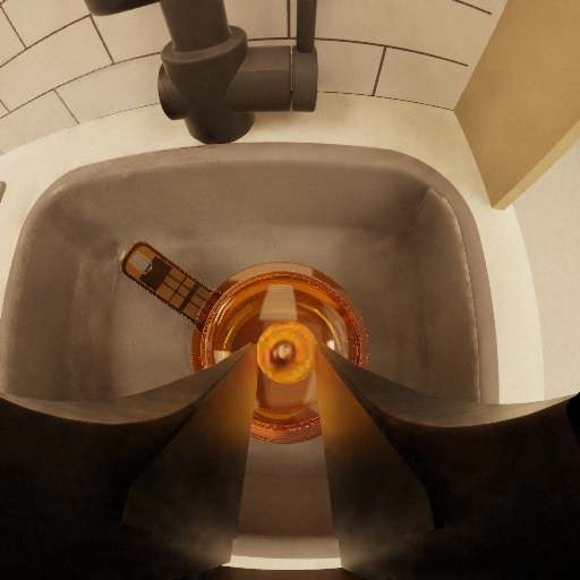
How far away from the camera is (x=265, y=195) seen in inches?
5.78

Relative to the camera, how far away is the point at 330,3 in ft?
0.29

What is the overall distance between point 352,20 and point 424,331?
17.1cm

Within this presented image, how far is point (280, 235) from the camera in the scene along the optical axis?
0.589ft

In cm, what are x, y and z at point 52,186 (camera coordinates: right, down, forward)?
(-13.7, -6.0, 12.2)

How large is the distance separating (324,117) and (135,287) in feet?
0.51

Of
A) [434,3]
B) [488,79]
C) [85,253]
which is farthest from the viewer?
[85,253]

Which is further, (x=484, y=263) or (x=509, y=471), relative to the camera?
(x=484, y=263)

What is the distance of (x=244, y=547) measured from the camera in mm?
78

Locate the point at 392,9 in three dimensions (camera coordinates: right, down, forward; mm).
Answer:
(48, -131, 85)

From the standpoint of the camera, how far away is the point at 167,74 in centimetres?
9.1

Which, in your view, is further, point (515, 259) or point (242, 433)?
point (515, 259)

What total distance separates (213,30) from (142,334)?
0.17 metres

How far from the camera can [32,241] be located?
0.12 metres

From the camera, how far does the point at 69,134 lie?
0.14m

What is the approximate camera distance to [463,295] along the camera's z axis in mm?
109

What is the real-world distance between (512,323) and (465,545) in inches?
4.94

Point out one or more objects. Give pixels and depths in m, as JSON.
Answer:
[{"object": "tap lever", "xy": [308, 67], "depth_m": 0.093}, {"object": "amber clear pot", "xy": [173, 291], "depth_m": 0.143}]
